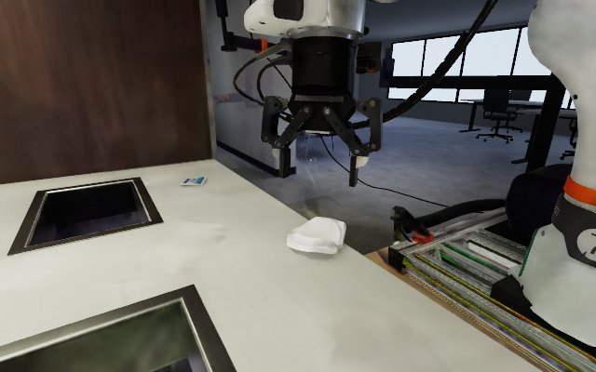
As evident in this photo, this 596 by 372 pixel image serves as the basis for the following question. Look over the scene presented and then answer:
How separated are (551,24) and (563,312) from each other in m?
0.313

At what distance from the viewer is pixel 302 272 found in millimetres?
361

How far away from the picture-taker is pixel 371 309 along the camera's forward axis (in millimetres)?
303

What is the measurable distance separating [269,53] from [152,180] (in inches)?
18.09

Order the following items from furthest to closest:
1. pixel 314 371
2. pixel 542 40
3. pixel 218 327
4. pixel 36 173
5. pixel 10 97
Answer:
1. pixel 36 173
2. pixel 10 97
3. pixel 542 40
4. pixel 218 327
5. pixel 314 371

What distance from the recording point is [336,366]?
0.790 ft

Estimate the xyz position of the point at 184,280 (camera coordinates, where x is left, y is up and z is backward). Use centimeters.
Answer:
(12.8, -10.7, -34.4)

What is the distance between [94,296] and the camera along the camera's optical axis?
318mm

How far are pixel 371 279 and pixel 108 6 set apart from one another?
771mm

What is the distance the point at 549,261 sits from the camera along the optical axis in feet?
1.194

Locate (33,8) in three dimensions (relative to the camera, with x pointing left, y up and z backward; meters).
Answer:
(0.524, 0.352, -0.604)

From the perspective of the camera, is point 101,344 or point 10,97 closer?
point 101,344

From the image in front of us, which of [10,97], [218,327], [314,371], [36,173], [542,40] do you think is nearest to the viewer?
[314,371]

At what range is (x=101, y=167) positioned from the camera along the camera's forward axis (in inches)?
29.13

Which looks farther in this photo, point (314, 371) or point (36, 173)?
point (36, 173)

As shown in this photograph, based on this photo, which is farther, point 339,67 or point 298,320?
point 339,67

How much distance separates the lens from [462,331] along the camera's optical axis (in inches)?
10.87

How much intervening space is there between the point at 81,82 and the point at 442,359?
2.703 ft

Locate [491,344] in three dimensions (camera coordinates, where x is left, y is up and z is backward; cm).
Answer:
(-16.7, -13.7, -26.3)

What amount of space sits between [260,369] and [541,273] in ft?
1.177

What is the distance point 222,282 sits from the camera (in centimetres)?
34.2

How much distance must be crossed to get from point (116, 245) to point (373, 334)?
1.155 ft

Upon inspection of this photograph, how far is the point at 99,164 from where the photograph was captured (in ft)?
2.414
